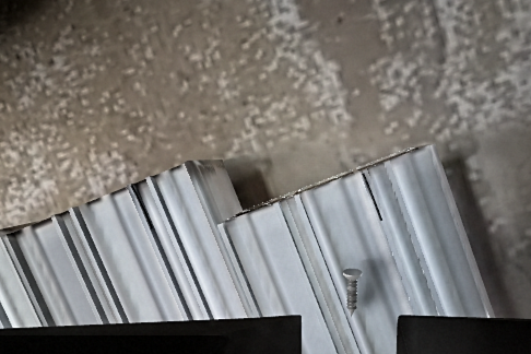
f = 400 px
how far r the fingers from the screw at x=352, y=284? Close to 0.064 meters.
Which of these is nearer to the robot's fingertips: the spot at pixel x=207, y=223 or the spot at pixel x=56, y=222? That would be the spot at pixel x=207, y=223.
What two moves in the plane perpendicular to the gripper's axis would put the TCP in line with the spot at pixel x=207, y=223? It's 0.051 meters to the left and 0.016 meters up in the gripper's frame.
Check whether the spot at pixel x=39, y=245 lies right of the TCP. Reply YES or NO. NO
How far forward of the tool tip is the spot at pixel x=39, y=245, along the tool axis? Estimated 0.083 meters.
